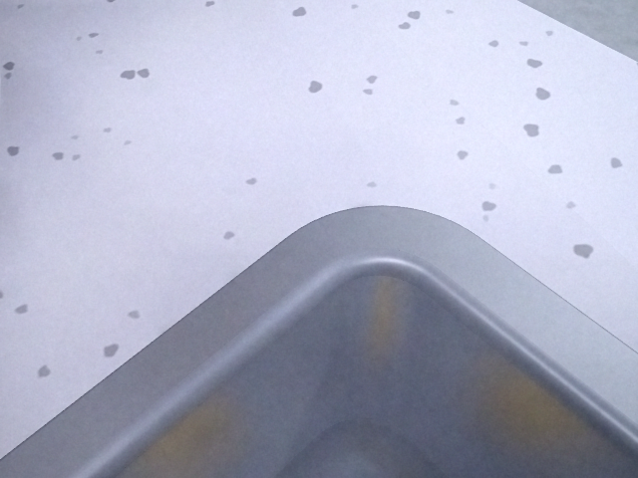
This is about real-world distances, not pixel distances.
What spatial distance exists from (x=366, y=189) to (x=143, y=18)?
83 millimetres

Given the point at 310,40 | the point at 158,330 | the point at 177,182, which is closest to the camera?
the point at 158,330

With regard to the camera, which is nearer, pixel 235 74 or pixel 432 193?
pixel 432 193

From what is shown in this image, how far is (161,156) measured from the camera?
14.9 centimetres

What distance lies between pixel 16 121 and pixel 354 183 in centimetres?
8.2

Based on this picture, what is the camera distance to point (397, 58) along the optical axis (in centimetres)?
16.5

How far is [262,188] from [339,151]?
0.020 metres

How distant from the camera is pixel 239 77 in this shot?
6.42 inches

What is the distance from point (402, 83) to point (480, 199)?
3.9 cm

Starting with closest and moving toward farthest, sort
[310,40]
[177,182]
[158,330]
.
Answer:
[158,330]
[177,182]
[310,40]

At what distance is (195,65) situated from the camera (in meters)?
0.166

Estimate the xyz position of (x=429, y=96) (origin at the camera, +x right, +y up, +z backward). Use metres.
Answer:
(0.026, 0.034, -0.157)

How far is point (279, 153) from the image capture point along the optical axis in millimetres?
148

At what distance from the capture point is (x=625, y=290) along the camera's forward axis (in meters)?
0.126

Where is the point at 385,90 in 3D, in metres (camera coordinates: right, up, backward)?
(0.016, 0.036, -0.159)

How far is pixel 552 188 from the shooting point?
140 millimetres

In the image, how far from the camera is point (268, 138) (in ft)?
0.496

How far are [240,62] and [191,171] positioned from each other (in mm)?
37

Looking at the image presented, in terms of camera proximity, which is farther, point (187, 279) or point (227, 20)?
point (227, 20)

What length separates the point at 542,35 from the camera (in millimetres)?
168

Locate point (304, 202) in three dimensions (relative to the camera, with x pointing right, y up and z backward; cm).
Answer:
(-0.3, 0.8, -14.0)

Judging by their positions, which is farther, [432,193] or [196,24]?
[196,24]
